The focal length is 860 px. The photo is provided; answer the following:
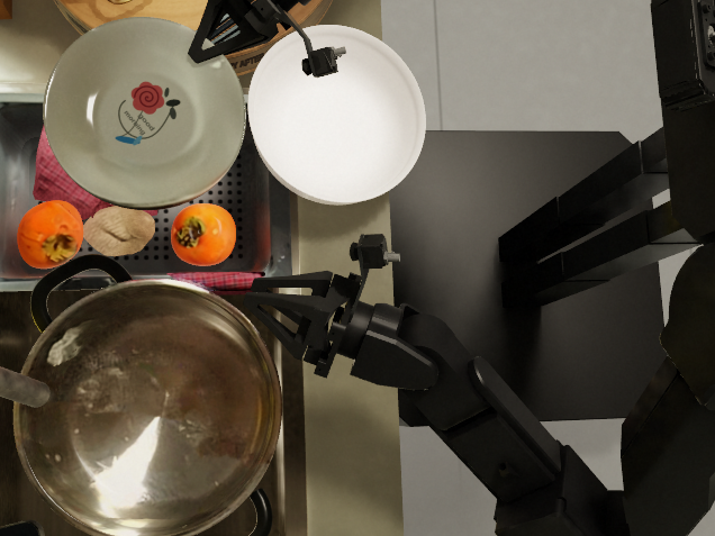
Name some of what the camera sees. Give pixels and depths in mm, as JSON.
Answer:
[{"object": "grey tap", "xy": [20, 390], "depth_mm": 703}, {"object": "white plate", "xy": [116, 139], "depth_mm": 868}, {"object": "orange persimmon", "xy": [54, 244], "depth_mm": 1046}, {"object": "silver steel pot", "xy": [138, 372], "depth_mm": 1118}]

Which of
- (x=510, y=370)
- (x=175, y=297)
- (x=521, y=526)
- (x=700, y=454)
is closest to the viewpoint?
(x=700, y=454)

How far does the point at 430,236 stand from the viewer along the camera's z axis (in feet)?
5.736

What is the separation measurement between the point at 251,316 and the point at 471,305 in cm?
64.3

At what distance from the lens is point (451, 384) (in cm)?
82.7

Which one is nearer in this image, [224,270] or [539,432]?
[539,432]

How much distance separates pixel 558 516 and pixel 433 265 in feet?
3.066

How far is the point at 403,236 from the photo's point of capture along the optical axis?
5.714 feet

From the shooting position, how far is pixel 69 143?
0.846 meters

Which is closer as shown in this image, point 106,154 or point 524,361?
point 106,154

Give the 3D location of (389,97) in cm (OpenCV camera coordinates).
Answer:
(4.0, -21.3, 107.1)

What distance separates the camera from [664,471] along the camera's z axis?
0.794 metres

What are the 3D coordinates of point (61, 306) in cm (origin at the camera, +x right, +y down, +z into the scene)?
(-41.1, 5.3, 118.9)

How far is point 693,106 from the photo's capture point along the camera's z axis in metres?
0.652

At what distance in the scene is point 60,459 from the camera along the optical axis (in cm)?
105.7

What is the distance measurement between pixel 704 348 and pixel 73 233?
0.734 meters

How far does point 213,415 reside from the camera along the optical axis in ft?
3.678

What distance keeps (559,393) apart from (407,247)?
42.4 centimetres
